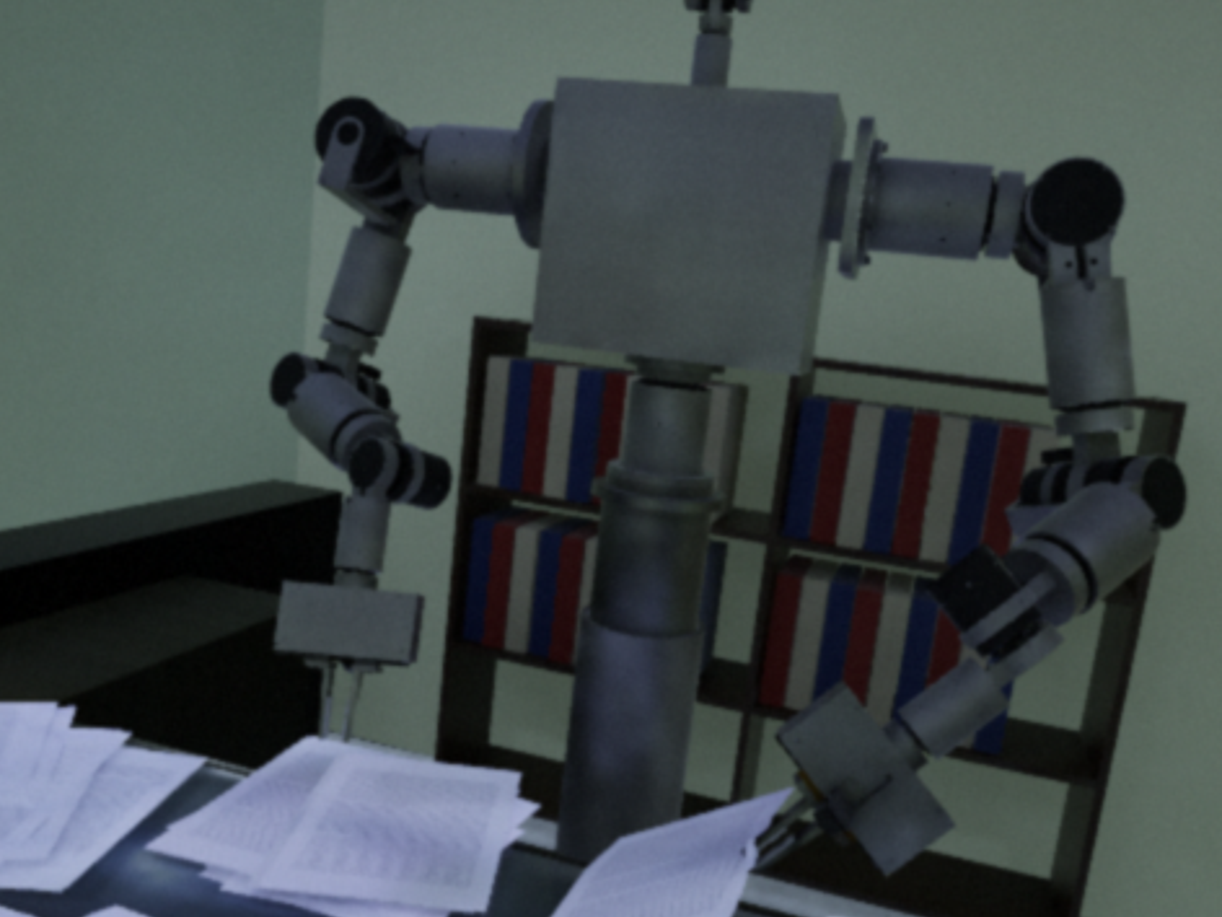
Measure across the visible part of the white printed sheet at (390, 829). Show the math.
Physical size ~ 20.7 cm
Edge pixels: (303, 819), (502, 842)
Size in the image = sqrt((502 - 303)**2 + (842 - 819)**2) = 200 px
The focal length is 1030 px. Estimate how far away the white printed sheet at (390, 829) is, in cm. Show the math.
Distance from the camera = focal length * physical size / size in the image = 1030 * 20.7 / 200 = 106.6 cm
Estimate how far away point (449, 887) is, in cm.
98.2
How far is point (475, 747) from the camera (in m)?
2.836
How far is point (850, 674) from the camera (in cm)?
232.3
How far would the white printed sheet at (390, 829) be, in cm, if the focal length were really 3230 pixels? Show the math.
Distance from the camera = focal length * physical size / size in the image = 3230 * 20.7 / 200 = 334.3 cm
